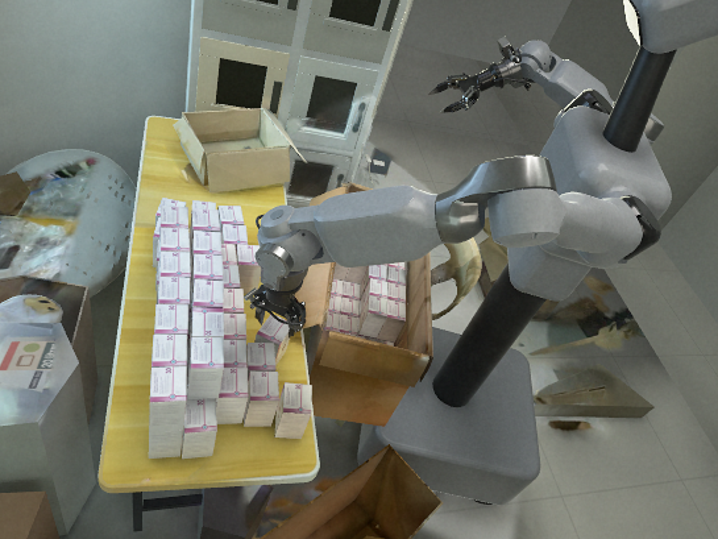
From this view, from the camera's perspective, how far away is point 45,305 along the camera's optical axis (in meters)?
1.331

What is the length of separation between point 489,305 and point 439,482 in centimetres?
59.8

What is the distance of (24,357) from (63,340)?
72 millimetres

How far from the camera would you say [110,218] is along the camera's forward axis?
1681 millimetres

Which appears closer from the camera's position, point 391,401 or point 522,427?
point 391,401

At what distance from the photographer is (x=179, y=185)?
1.467m

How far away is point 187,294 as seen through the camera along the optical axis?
1003mm

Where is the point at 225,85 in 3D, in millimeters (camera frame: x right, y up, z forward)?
(-373, 521, 1617)

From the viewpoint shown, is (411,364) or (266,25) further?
(266,25)

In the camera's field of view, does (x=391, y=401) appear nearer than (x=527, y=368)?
Yes

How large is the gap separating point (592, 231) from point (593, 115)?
0.443 metres

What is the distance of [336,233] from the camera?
79.9 centimetres

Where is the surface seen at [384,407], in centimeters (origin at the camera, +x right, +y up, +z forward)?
(6.3, -33.9, 136.9)

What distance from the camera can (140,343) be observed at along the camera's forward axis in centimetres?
112.9

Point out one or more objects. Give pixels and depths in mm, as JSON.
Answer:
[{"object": "empty carton", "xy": [212, 148], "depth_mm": 1597}]

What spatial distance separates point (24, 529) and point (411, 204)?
3.076ft

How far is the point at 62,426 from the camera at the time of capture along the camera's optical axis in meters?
1.173

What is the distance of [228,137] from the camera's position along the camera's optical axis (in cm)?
163.7
